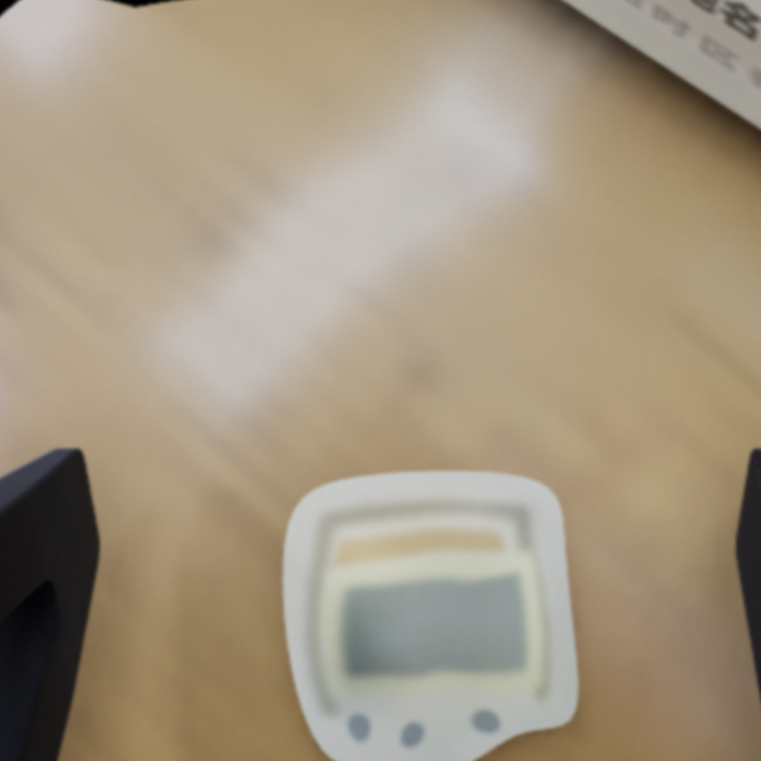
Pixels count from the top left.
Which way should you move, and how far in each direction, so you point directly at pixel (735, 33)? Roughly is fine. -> 4cm right, 4cm up
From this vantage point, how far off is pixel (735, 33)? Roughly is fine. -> 14cm
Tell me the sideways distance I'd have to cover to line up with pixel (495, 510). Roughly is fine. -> 1cm right
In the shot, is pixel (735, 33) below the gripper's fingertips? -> no
